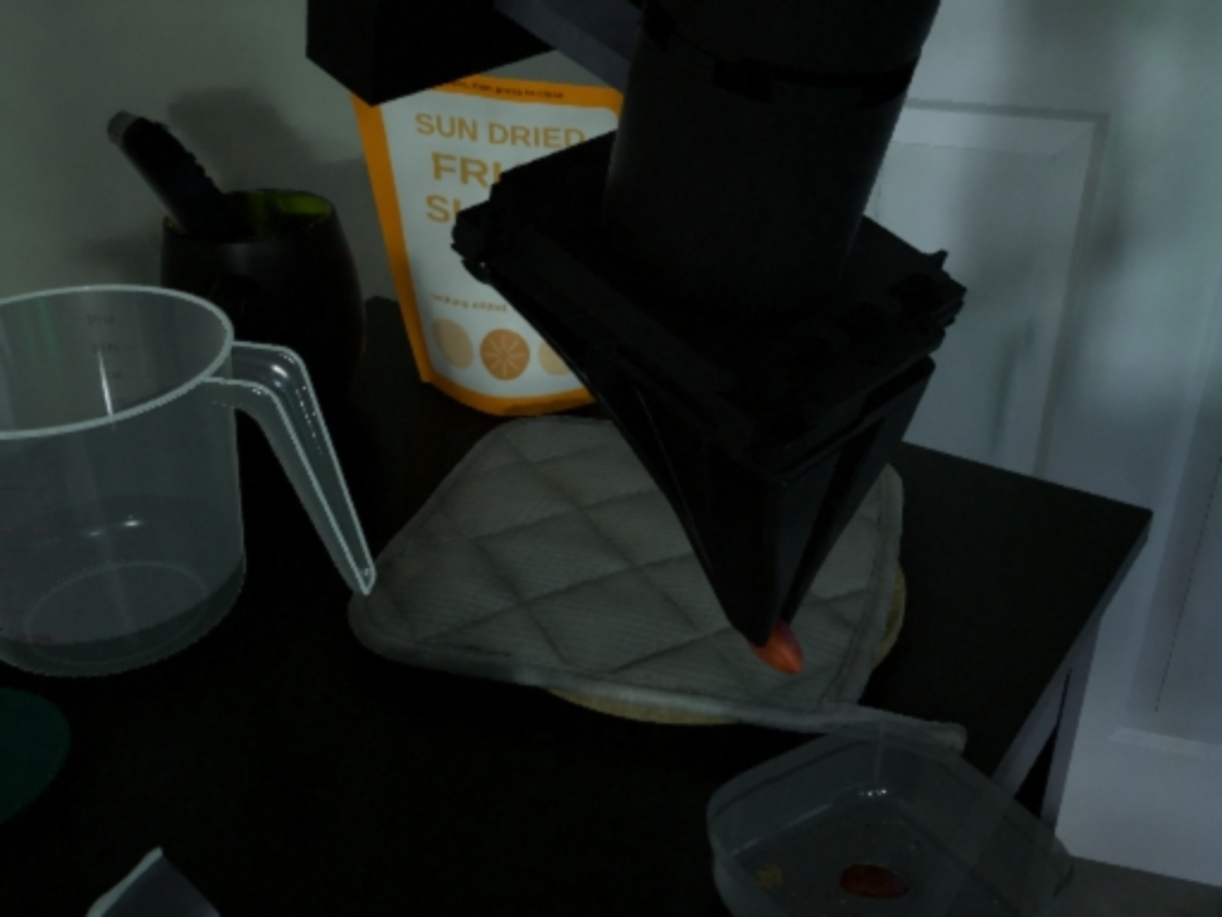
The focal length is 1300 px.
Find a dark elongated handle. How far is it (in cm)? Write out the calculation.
Pixel: (184, 201)
Endpoints: (154, 198), (196, 164)
Size in the image = √((196 − 154)² + (198 − 164)²) = 54 px
True size ≈ 2.7 cm
Depth = focal length × true size / size in the image = 1300 × 2.7 / 54 = 65.0 cm
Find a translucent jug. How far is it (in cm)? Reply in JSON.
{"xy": [87, 435], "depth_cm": 43.8}
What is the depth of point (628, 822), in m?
0.439
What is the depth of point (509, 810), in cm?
44.4
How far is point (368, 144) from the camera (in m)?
0.659
